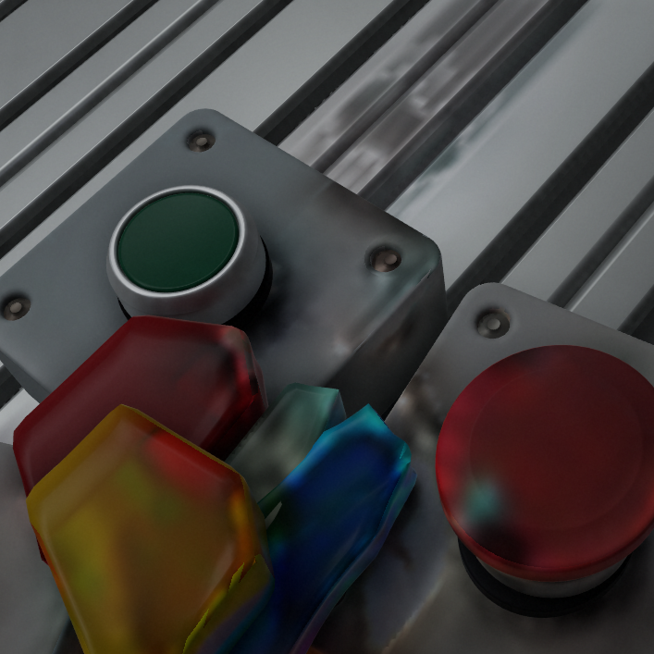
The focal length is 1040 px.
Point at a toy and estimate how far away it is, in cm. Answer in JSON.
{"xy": [216, 524], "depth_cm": 14.4}
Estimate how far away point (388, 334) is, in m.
0.202
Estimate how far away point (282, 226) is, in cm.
21.3
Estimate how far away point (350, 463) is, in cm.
16.2
